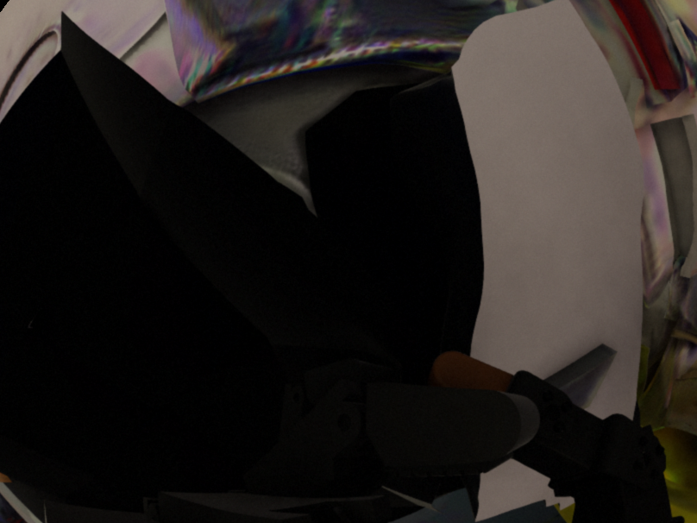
Give me the depth of point [196, 423].
Answer:
Looks like 252 mm.
Give me the depth of point [270, 181].
Answer:
Looks like 99 mm.
Give me the depth of point [568, 408].
Answer:
Looks like 79 mm.
Give me the depth of point [668, 391].
Answer:
Looks like 293 mm.
Give me the depth of point [135, 182].
Answer:
Looks like 156 mm.
Give me the depth of point [249, 310].
Answer:
Looks like 193 mm.
